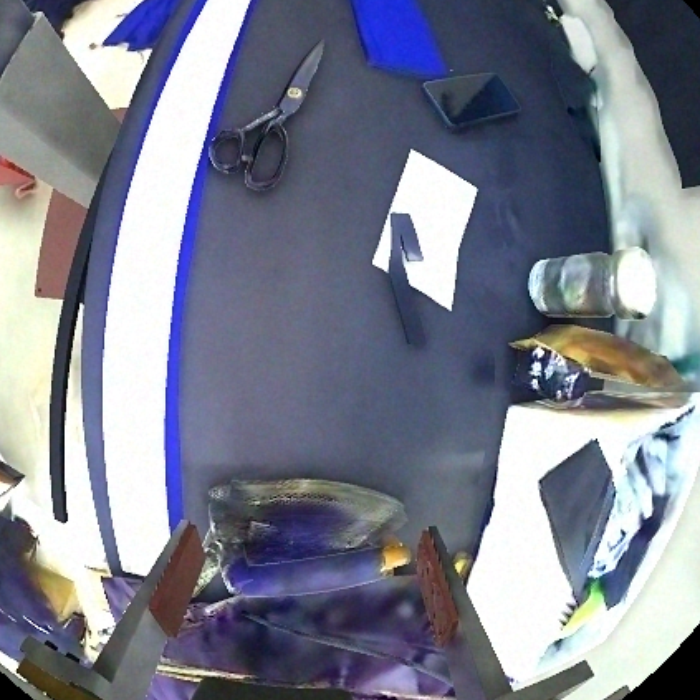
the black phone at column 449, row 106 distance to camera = 34 cm
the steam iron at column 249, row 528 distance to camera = 29 cm
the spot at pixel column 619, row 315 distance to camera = 28 cm
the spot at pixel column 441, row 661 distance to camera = 31 cm
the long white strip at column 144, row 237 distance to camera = 28 cm
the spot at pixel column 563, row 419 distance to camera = 31 cm
